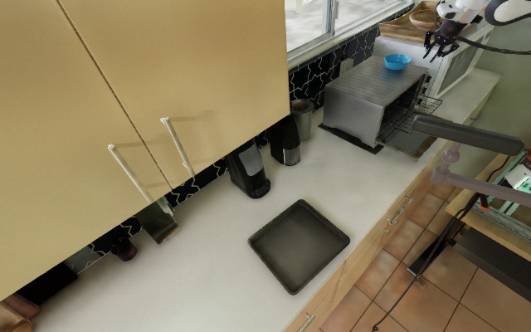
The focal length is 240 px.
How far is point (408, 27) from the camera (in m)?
1.231
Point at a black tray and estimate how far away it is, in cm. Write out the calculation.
Location: (290, 243)
Endpoints: (268, 269), (325, 217)
Size in pixels = √((325 − 268)² + (269 − 217)²) = 77 px
Actual size ≈ 28.5 cm
Depth = focal length × actual size / size in pixels = 240 × 28.5 / 77 = 88.8 cm
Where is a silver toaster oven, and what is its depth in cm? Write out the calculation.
Location: (361, 95)
Endpoints: (377, 153), (396, 69)
Size in pixels = √((396 − 377)² + (153 − 69)²) = 86 px
Actual size ≈ 41.3 cm
Depth = focal length × actual size / size in pixels = 240 × 41.3 / 86 = 115.3 cm
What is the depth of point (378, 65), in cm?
122.9
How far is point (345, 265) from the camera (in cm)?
93.5
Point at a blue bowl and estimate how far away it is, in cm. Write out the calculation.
Location: (395, 61)
Endpoints: (384, 61), (409, 61)
Size in pixels = 409 − 384 = 25 px
Actual size ≈ 12.5 cm
Depth = focal length × actual size / size in pixels = 240 × 12.5 / 25 = 120.0 cm
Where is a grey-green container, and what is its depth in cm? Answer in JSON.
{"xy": [304, 108], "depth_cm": 117.5}
